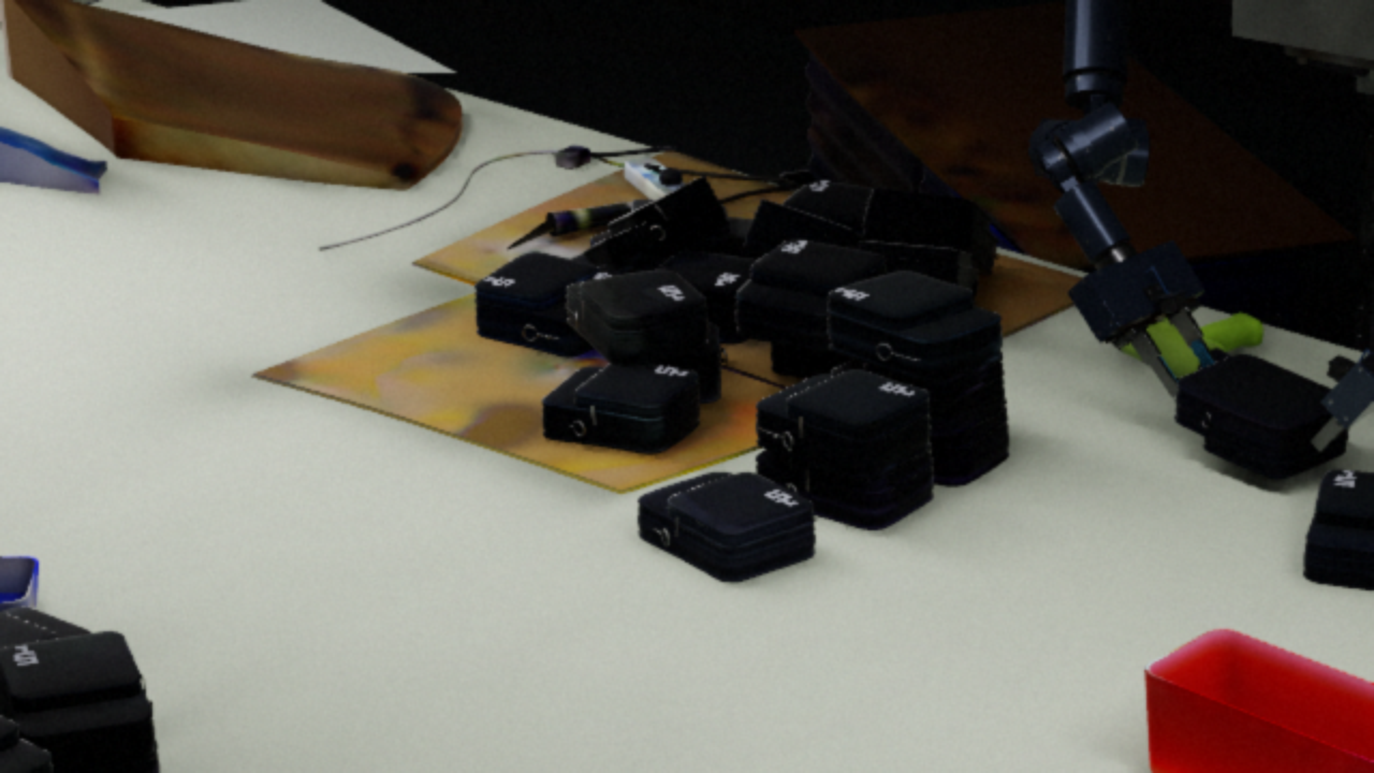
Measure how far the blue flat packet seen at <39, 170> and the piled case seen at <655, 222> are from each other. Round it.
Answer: 1.0 m.
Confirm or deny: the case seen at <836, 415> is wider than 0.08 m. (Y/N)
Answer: Y.
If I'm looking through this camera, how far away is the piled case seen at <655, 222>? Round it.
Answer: 5.1 m.
